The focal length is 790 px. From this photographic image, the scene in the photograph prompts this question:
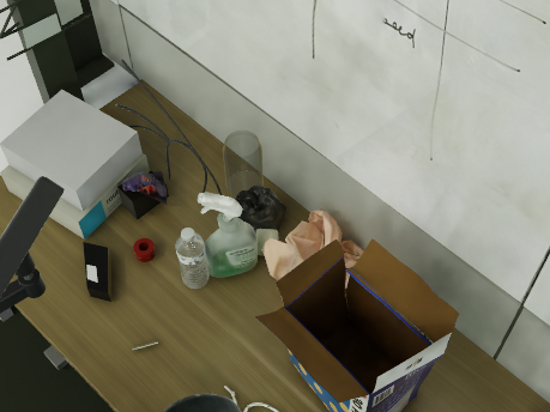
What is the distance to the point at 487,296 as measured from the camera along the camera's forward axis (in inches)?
61.38

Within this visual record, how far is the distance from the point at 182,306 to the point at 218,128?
0.491 m

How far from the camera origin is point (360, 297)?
1605mm

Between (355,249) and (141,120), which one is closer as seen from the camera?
(355,249)

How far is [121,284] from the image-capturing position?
5.876ft

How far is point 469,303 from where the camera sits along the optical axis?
5.325 feet

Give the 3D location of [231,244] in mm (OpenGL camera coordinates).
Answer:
(-93, -84, -1702)

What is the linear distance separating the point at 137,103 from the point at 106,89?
10.6 cm

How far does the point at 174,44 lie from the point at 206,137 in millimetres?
255

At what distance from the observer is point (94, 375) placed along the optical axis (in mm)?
1659

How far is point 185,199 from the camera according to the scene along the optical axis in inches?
76.06

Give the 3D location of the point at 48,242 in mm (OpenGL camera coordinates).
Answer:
(-537, -87, -1861)

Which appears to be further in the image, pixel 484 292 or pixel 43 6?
pixel 43 6

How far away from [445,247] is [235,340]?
0.491m

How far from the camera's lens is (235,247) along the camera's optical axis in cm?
170.8

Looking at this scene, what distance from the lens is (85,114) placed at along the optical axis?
189.8 centimetres

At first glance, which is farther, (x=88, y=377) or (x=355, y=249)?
(x=355, y=249)
